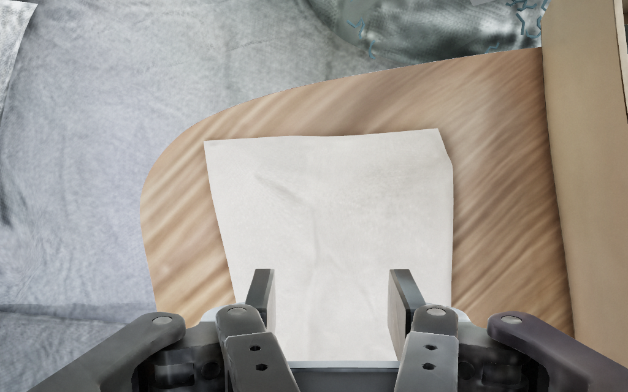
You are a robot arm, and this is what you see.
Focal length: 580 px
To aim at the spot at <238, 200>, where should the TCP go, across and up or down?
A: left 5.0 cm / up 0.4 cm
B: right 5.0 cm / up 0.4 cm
A
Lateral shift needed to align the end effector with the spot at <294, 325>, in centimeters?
left 1.7 cm
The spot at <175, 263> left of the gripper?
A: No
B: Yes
B
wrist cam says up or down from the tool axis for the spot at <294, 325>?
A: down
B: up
A
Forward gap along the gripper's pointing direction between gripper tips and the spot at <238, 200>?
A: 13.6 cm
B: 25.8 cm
A
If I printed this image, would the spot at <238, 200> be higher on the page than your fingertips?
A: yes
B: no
A
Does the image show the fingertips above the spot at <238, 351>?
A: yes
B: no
A
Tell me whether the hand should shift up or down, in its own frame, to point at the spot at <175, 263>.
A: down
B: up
A
